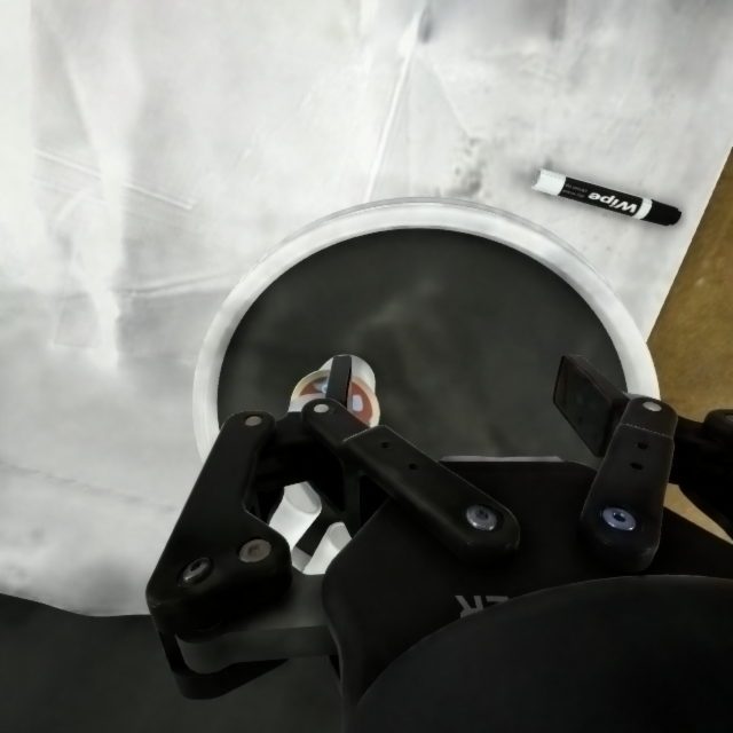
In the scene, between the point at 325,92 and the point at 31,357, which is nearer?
the point at 325,92

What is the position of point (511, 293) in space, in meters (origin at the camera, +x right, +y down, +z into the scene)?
(0.084, -0.042, 0.233)

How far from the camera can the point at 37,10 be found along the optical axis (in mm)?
361

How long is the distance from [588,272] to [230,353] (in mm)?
219

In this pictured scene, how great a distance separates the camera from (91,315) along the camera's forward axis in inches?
18.28

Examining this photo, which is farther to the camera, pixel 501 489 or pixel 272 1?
pixel 272 1

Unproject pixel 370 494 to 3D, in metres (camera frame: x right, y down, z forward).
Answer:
(0.001, 0.032, 0.100)

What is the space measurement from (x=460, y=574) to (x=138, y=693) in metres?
0.58

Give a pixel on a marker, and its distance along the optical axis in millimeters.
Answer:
(623, 202), 347 millimeters

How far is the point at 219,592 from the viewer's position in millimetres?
65

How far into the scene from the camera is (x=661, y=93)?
0.33 m

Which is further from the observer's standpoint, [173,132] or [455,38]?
[173,132]

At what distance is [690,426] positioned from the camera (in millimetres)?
115

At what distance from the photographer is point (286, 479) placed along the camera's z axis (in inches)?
4.57

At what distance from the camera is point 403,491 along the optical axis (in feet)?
0.27

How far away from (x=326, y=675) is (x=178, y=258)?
0.54m

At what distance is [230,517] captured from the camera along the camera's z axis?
0.259 ft

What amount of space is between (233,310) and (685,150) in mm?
394
